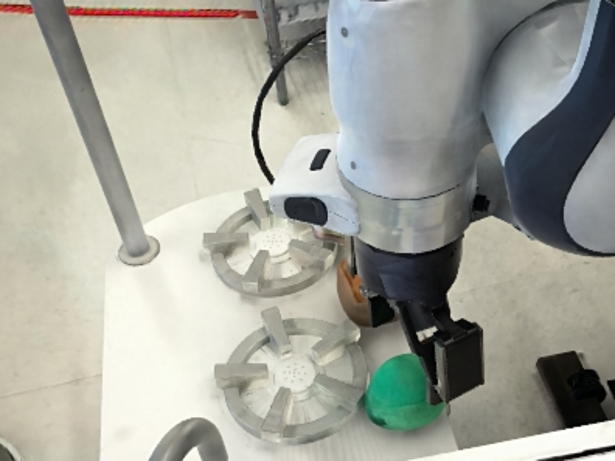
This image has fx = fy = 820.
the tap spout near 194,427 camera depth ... 54.0 centimeters
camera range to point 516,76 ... 42.0 centimeters
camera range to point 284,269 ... 83.9 centimeters
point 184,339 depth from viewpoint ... 79.3 centimeters
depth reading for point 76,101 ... 73.3 centimeters
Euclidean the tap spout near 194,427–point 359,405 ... 19.8 centimeters
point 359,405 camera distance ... 69.7 centimeters
